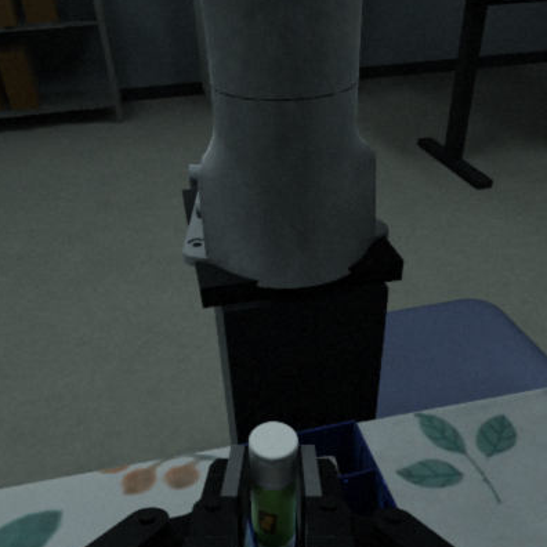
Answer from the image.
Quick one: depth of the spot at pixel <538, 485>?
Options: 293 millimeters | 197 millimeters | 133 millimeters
293 millimeters

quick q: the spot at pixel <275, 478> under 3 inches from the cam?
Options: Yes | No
No

